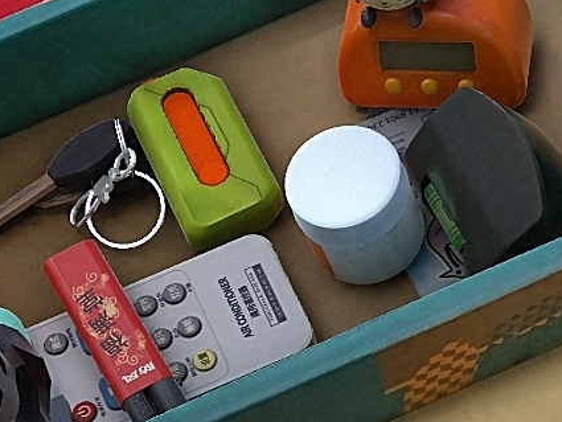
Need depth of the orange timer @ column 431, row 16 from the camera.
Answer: Roughly 92.3 cm from the viewpoint.
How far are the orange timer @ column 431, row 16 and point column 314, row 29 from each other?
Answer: Best guess: 7.7 cm.
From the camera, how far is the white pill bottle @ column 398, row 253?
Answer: Estimated at 91.0 cm.
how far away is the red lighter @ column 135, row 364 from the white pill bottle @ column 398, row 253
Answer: I get 10.1 cm.
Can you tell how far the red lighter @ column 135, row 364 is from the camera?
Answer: The red lighter @ column 135, row 364 sits about 88.9 cm away.
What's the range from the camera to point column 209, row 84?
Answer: I'd say 95.9 cm.
